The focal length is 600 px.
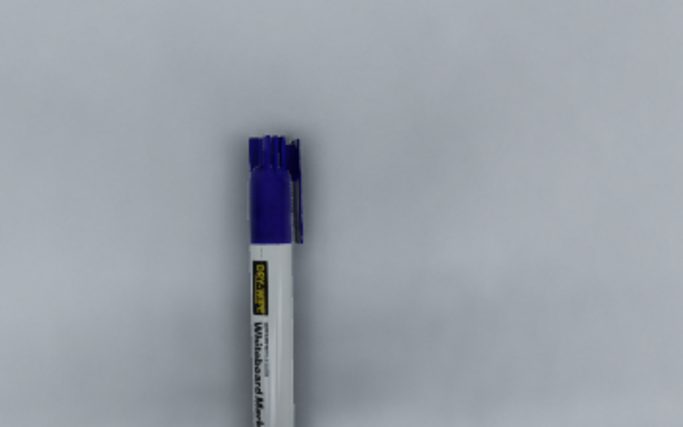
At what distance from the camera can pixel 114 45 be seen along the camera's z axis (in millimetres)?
219

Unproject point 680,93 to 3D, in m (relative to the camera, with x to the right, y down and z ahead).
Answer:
(0.122, -0.042, 0.238)

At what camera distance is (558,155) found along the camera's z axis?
0.233 m

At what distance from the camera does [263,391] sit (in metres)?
0.206

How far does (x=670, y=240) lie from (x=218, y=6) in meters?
0.188

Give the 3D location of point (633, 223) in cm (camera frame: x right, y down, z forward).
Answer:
(10.8, 0.5, 23.5)

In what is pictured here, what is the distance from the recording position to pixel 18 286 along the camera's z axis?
21.2 cm

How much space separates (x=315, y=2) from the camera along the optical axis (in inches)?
8.91

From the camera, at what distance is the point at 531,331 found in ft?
0.756

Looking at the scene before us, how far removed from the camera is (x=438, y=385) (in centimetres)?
22.6

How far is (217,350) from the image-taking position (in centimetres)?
21.9

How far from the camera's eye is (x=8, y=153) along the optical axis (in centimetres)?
21.4

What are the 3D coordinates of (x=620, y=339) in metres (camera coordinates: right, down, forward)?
(0.104, 0.049, 0.234)
